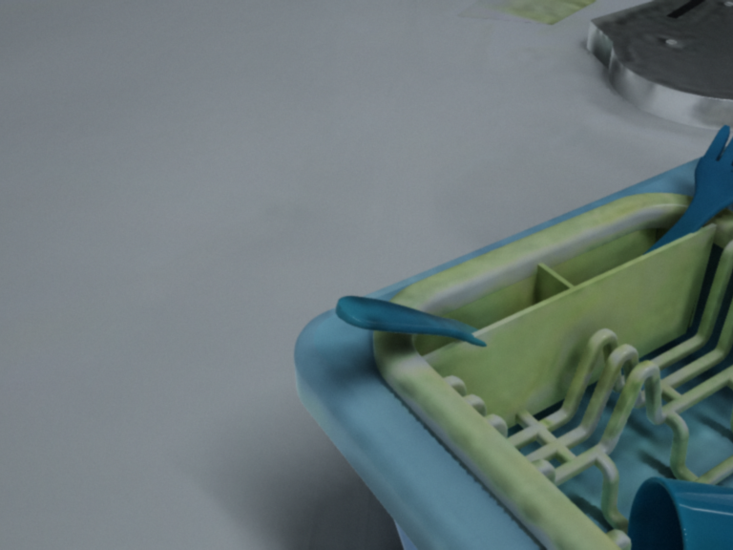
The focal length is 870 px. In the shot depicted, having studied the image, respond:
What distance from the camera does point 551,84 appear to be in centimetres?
61.0

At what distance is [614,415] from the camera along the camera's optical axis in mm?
260

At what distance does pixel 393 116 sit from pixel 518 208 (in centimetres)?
13.1

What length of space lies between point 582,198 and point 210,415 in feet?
0.818

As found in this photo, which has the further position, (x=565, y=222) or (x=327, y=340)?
(x=565, y=222)

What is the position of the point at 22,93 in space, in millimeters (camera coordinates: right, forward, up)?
(-239, 614, 127)

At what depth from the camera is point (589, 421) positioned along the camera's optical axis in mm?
268

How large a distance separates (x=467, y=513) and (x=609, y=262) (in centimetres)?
12.8

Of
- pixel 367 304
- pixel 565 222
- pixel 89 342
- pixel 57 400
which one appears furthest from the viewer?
pixel 89 342

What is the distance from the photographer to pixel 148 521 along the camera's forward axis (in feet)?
1.066

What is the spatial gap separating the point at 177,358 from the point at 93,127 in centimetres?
24.0

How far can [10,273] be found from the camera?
448 mm

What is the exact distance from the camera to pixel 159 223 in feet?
1.578

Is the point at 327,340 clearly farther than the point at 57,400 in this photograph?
No

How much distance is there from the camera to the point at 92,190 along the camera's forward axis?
510mm

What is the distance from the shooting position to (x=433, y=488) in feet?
0.696

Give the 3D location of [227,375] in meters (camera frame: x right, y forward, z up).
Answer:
(-0.061, 0.385, -0.044)
